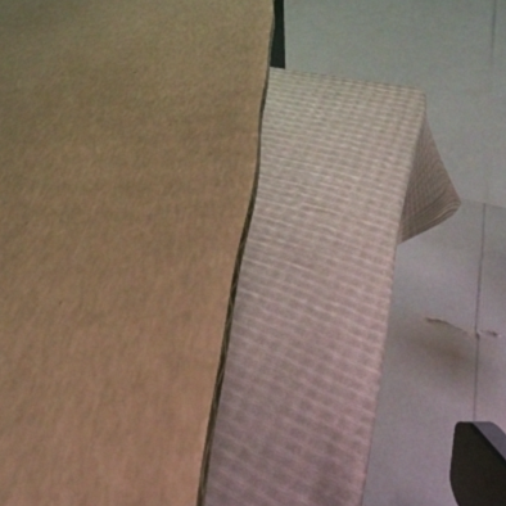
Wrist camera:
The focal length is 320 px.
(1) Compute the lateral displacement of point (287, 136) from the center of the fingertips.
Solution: Right 0.030 metres
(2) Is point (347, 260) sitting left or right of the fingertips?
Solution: Right
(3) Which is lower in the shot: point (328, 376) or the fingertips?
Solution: The fingertips
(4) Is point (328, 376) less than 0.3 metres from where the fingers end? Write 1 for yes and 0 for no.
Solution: 1
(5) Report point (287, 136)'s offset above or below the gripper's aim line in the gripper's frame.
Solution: Up 0.100 metres
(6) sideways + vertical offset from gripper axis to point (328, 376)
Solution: Right 0.043 metres, down 0.062 metres
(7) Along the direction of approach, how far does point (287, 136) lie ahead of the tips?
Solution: 0.243 metres
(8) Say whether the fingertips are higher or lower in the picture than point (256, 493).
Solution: Higher
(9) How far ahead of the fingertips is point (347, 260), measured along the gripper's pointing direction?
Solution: 0.158 metres
